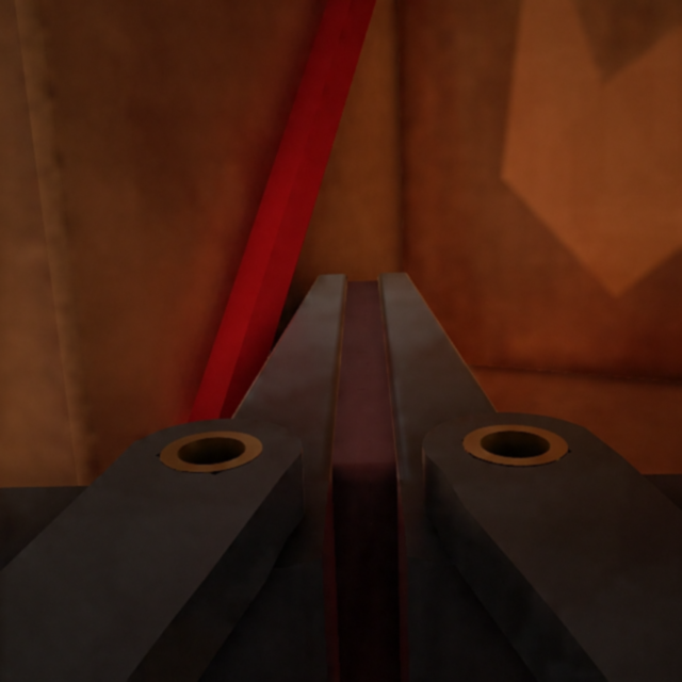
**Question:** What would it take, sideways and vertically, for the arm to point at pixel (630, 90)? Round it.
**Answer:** right by 5 cm; up by 4 cm

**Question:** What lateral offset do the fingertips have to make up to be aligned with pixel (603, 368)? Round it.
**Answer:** right by 5 cm

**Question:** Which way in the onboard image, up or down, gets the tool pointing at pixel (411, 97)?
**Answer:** up

